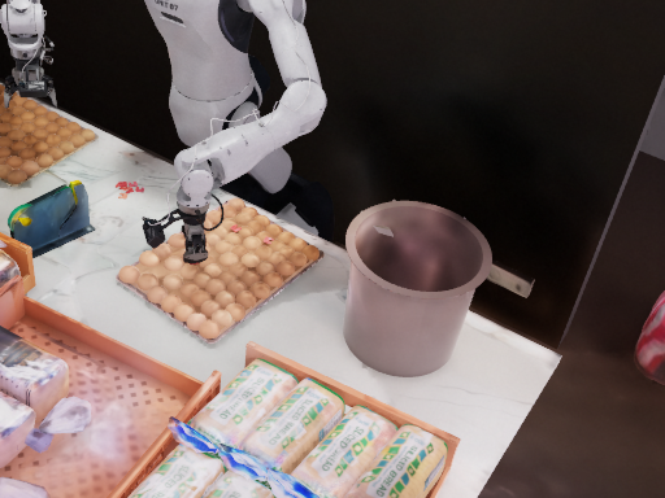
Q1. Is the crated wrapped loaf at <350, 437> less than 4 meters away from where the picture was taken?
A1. yep

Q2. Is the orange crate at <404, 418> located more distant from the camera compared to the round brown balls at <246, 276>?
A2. nope

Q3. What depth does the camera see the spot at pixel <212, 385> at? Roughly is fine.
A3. Depth: 2.0 meters.

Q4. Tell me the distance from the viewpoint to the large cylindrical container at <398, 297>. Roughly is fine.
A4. It's roughly 2.0 meters from the lens.

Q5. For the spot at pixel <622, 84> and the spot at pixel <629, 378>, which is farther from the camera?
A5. The more distant is the spot at pixel <629, 378>.

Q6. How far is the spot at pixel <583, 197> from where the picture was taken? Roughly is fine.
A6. 2.9 meters from the camera.

